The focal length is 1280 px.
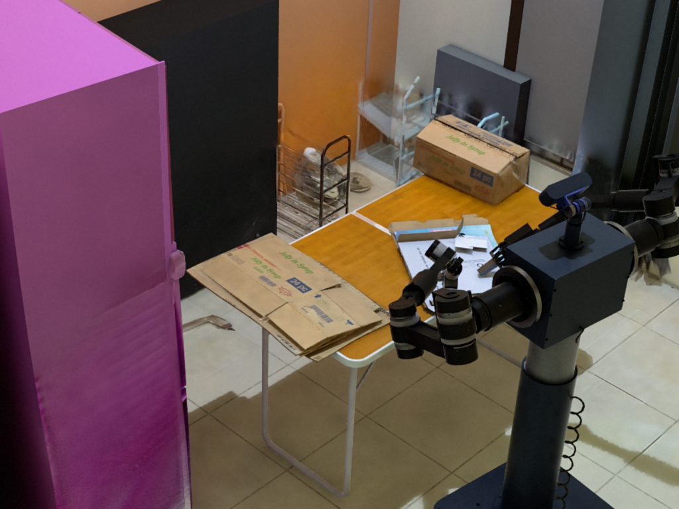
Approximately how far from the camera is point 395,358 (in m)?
4.940

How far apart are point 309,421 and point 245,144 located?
115.5 centimetres

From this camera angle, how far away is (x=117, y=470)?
12.522ft

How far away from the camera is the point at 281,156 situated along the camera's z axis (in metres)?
5.679

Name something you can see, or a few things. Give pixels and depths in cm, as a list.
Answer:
- purple cabinet door [177, 304]: 367.8 cm
- closed brown carton [473, 171]: 452.3 cm
- bent brownish strip [208, 317]: 508.5 cm
- flattened carton [302, 286]: 400.6 cm
- wire shoe rack [321, 173]: 528.2 cm

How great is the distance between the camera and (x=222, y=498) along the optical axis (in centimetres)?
429.0

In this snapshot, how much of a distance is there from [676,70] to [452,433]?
1.644m

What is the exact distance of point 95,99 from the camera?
10.349ft

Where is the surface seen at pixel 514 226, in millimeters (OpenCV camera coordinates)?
(606, -95, 4440)

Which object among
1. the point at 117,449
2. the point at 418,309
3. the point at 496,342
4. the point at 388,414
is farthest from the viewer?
the point at 496,342

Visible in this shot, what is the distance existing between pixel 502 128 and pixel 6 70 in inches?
108.66

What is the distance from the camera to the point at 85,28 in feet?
11.088

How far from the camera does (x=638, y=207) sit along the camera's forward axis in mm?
3889

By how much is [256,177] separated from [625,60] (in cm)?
152.8

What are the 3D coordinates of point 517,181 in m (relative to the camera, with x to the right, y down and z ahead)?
(0.639, -0.263, 4.608)

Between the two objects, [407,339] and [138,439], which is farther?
[138,439]

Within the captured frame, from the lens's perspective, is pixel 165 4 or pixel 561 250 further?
pixel 165 4

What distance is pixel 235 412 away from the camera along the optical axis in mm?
4647
